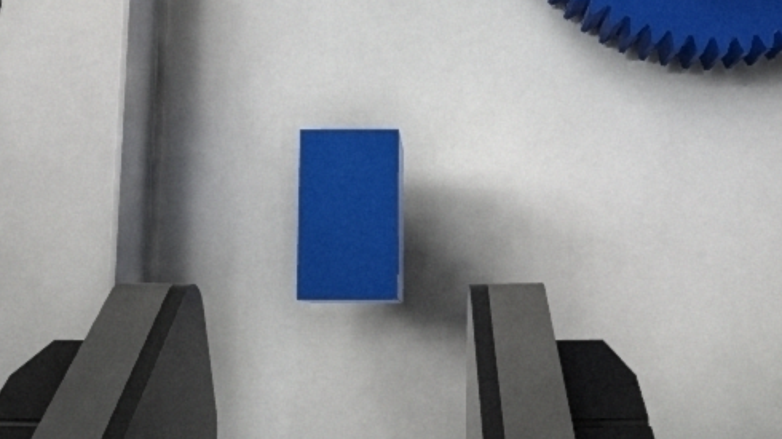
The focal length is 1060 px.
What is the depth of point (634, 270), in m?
0.154
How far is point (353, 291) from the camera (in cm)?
12.8
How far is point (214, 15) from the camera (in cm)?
16.0
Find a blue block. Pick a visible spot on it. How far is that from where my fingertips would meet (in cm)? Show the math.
Where the fingertips would meet: pixel (331, 409), depth ≈ 9.5 cm
Blue block: pixel (331, 213), depth ≈ 12.9 cm
Forward = object depth − fingertip depth = 12.9 − 9.5 = 3.4 cm
Right of the fingertips ≈ -0.4 cm
Down from the fingertips ≈ -1.6 cm
Straight-line distance = √(forward² + right² + down²) = √(3.4² + (-0.4)² + (-1.6)²) = 3.8 cm
